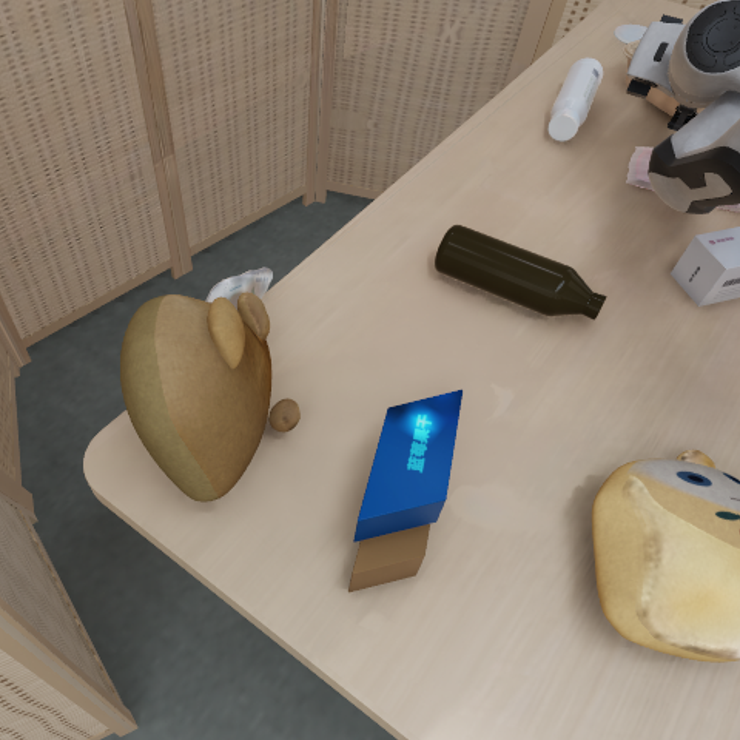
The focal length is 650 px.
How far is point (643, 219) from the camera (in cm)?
88.7
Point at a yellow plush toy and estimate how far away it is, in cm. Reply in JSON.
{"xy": [729, 586], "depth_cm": 52.4}
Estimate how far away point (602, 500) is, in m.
0.572
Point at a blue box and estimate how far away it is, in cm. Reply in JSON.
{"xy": [406, 449], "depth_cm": 57.1}
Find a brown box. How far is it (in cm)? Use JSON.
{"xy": [383, 563], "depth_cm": 55.8}
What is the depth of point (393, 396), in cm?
71.7
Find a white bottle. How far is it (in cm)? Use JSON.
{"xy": [581, 82], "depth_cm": 98.6}
